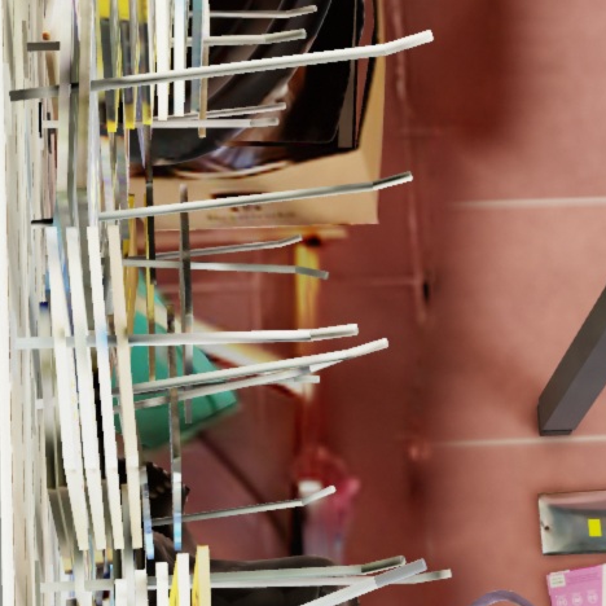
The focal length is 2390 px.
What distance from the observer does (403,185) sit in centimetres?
303.1

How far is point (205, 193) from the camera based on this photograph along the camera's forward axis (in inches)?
108.47

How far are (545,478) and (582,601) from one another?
15.7cm

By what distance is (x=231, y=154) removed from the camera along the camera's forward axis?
2.772 metres

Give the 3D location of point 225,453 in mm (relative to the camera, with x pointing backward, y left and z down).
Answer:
(-2910, 94, 183)

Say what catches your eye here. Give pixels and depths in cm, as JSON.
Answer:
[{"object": "hanging packets", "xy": [95, 500], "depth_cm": 93.3}, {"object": "metal display hooks", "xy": [417, 566], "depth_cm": 86.2}]

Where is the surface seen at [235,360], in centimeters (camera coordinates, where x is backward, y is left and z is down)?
(-294.6, 8.4, 7.1)

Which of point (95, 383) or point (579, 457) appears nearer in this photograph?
point (95, 383)

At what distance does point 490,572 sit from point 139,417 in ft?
1.516

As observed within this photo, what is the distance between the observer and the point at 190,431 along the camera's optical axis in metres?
2.915

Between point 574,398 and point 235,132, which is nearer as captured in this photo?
point 235,132

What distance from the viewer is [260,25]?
284.5cm

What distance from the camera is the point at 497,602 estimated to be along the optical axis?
9.436 ft

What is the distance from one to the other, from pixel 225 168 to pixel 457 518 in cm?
51.9

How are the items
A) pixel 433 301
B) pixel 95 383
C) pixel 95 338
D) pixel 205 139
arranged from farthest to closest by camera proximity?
pixel 433 301 > pixel 205 139 > pixel 95 383 > pixel 95 338

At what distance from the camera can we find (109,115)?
1.084m

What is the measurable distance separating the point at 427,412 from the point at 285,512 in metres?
0.217

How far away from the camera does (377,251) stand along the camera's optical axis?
3002 millimetres
